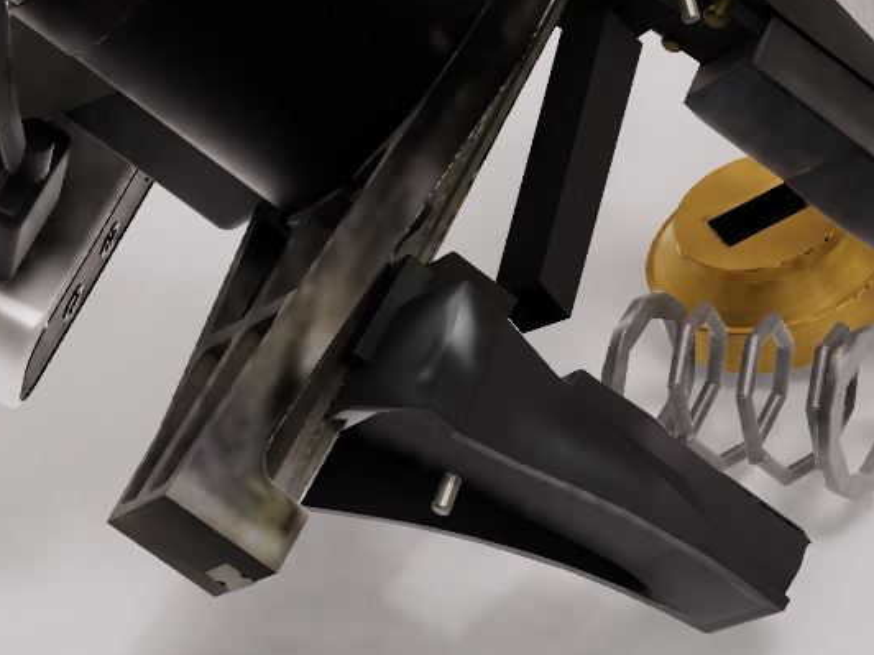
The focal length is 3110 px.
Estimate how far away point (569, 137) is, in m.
0.45
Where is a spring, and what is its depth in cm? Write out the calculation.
Location: (822, 401)
Edges: (736, 464), (773, 312)
Span in the image = √((773 - 736)² + (464 - 312)²) = 156 px
Physical span ≈ 2.5 cm
Distance from the camera = focal length × physical span / span in the image = 3110 × 2.5 / 156 = 49.8 cm
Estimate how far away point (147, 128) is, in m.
0.45
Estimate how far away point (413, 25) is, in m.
0.41
